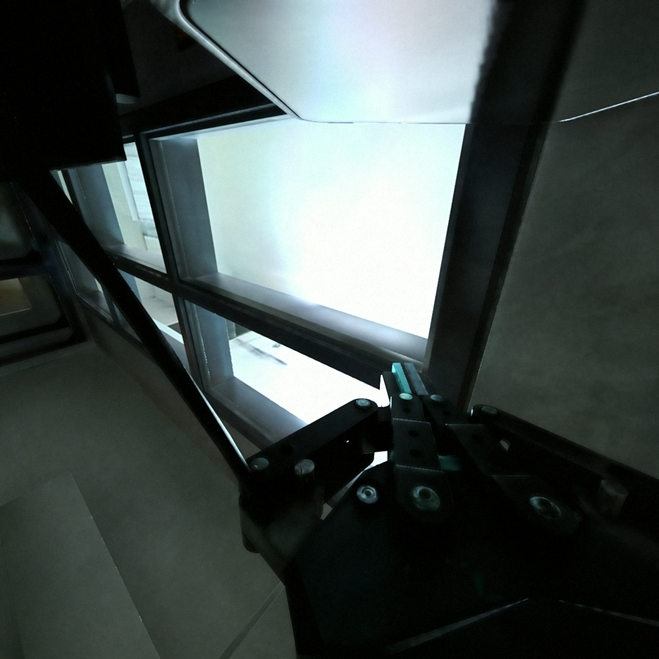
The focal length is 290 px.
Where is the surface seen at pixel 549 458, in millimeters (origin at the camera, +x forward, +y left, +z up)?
(94, -70, -41)

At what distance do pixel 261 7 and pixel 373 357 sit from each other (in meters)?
0.57

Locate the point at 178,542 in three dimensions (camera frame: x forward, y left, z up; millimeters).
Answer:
(1243, 640, -908)

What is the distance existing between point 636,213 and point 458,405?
35.3 cm

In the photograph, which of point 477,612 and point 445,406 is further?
point 445,406

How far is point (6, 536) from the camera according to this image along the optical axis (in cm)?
122.9

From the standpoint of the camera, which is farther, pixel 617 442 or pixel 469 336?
pixel 469 336

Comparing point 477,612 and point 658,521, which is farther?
point 658,521

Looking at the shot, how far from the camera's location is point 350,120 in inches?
8.44

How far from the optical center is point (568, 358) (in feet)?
0.99

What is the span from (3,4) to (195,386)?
75.5cm

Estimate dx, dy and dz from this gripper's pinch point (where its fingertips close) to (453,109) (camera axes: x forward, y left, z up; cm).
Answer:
(0.7, -3.3, 15.7)

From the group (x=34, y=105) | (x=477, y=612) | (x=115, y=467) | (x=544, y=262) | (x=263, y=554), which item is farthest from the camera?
(x=115, y=467)

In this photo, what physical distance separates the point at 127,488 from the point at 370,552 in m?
1.88

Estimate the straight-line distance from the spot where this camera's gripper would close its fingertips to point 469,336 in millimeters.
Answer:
336

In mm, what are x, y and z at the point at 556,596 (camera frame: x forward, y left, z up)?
(55, -42, -50)

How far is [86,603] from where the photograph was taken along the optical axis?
1.04 m

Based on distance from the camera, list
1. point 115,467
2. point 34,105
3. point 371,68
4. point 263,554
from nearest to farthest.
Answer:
point 263,554 < point 371,68 < point 34,105 < point 115,467

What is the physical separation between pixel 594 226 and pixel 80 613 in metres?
1.71

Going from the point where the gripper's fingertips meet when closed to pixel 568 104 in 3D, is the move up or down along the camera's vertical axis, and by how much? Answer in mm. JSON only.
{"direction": "up", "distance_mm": 148}

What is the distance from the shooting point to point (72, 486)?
143.4 cm

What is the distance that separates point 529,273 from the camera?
0.977 feet

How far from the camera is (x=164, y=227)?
3.306 feet

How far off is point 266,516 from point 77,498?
1.91 m

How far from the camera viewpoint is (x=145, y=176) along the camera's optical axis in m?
0.95

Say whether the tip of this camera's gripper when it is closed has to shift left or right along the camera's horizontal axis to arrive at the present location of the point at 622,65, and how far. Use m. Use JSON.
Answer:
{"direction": "right", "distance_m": 0.063}

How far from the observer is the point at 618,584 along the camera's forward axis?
56 millimetres
